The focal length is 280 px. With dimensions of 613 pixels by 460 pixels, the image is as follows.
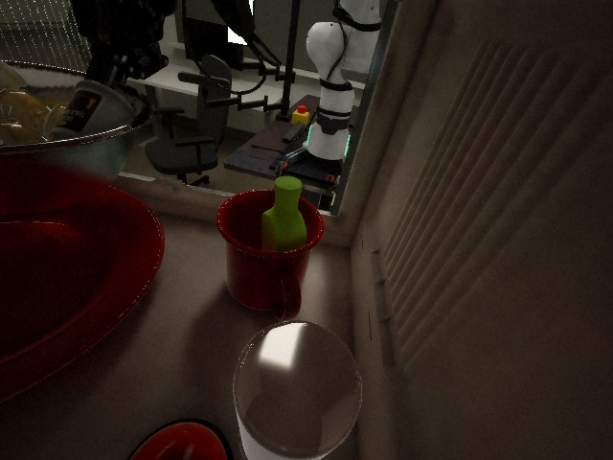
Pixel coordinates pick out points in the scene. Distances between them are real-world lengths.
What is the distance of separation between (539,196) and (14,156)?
0.871 feet

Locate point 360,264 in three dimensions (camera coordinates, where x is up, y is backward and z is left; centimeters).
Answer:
(-3.6, -28.5, -5.6)

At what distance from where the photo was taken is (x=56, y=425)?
176 millimetres

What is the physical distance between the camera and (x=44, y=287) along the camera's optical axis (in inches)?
9.19

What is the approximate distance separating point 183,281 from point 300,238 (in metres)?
0.14

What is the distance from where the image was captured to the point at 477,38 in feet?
0.49

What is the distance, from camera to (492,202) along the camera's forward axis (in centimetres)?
11.1

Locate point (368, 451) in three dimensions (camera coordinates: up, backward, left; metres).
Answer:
(-0.140, -0.174, -0.039)

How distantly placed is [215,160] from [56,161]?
202.4 centimetres

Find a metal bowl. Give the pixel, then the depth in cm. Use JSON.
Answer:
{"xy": [70, 165], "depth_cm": 19.3}

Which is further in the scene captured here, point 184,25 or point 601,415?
point 184,25

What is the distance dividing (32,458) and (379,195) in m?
0.31

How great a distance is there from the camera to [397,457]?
0.14 meters

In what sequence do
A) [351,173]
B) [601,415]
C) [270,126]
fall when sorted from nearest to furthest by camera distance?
[601,415], [351,173], [270,126]

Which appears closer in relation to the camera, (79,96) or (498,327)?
(498,327)

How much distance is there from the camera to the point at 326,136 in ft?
3.15

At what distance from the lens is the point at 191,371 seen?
0.21m

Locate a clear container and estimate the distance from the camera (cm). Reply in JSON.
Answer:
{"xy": [296, 375], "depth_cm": 14.0}

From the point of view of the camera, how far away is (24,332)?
20.4 centimetres
